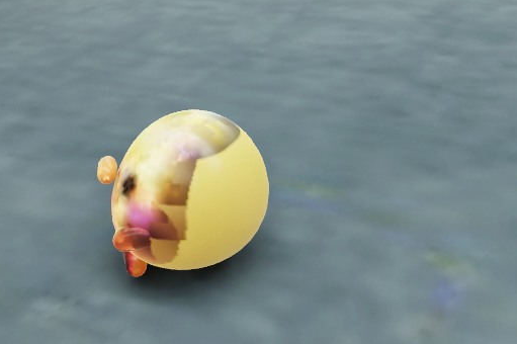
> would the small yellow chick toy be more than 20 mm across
Yes.
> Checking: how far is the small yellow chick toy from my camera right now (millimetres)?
164 mm.
